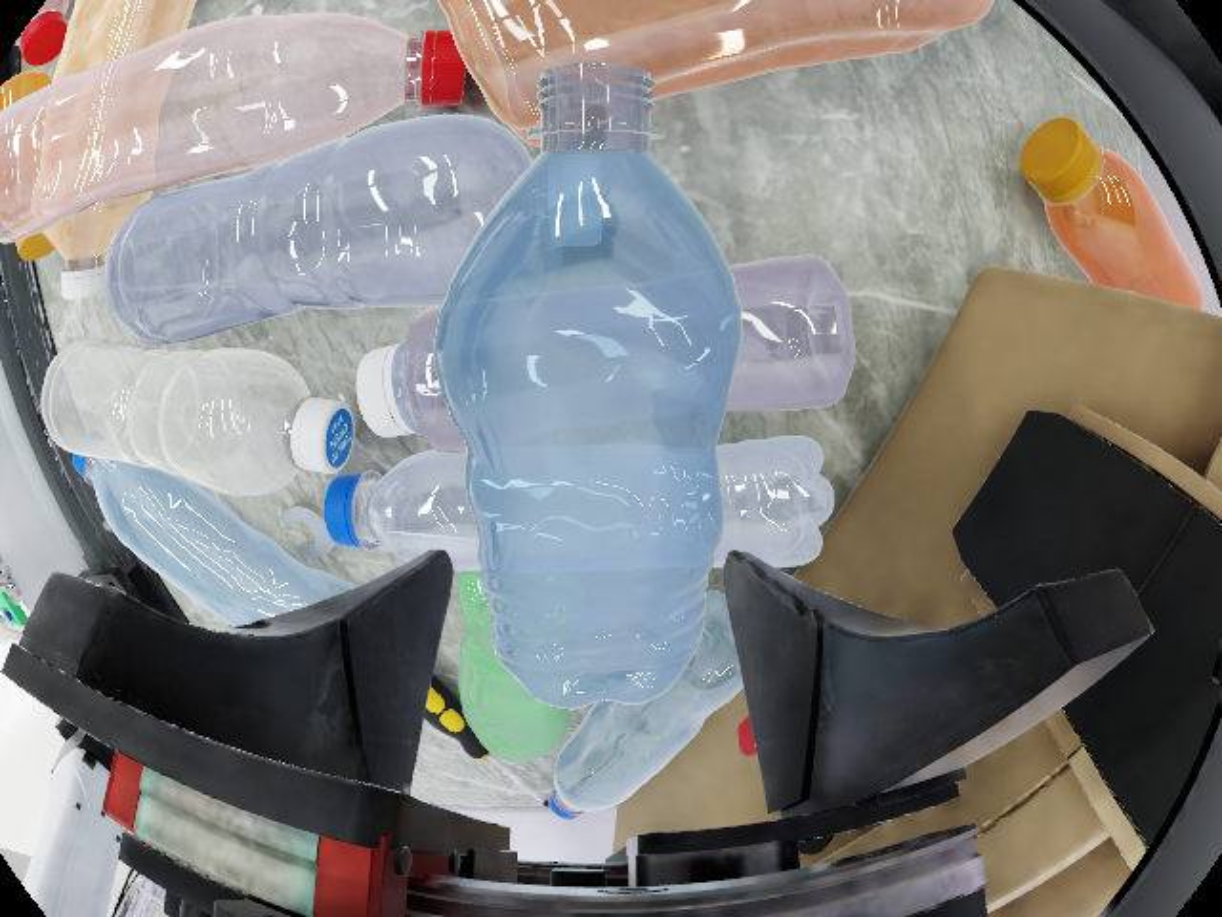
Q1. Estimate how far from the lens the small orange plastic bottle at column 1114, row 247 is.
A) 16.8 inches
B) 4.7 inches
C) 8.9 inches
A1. B)

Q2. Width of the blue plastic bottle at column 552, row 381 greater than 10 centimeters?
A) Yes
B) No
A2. B)

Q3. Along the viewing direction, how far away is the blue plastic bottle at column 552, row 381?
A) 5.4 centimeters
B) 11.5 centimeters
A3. B)

